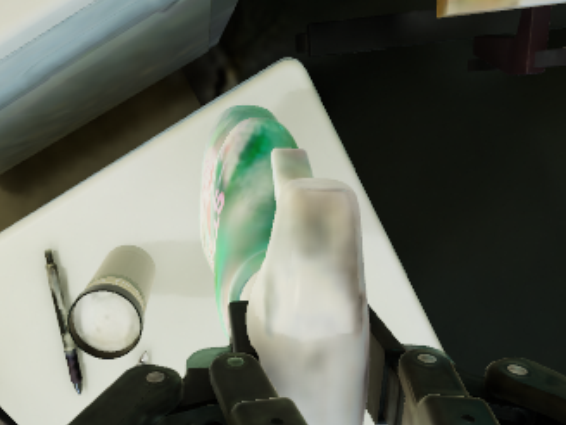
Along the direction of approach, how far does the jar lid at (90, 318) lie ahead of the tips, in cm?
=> Approx. 18.6 cm.
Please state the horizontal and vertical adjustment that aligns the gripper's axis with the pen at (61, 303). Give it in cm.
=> Left by 15.4 cm; down by 10.9 cm.
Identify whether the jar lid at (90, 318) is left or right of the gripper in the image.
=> Left.
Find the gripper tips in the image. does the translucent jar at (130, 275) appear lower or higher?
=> Higher.
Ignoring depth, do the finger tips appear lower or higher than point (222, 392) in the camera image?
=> Higher.
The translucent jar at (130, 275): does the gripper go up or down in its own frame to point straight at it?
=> Down.
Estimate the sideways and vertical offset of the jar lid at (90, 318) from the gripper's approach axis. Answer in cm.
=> Left by 10.7 cm; down by 8.0 cm.
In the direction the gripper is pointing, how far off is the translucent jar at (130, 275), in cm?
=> Approx. 21.8 cm.
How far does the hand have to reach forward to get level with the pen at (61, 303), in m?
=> Approx. 0.285 m.
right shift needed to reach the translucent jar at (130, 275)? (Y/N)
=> N.
